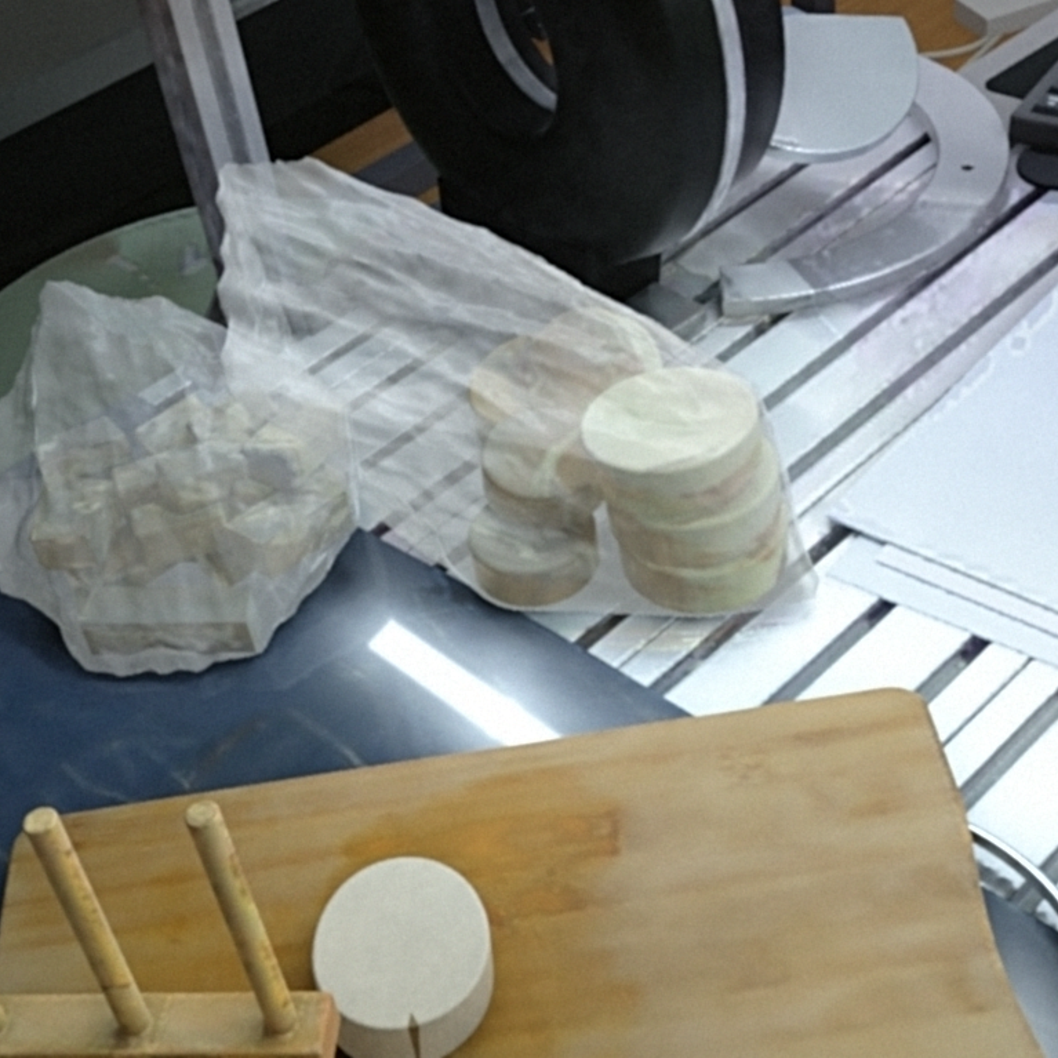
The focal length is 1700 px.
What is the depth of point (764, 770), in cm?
59.8
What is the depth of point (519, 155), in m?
0.81
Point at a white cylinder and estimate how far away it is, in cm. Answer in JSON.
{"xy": [436, 985], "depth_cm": 52.7}
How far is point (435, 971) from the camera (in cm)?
53.1
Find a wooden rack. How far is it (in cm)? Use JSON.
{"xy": [35, 1017], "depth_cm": 49.1}
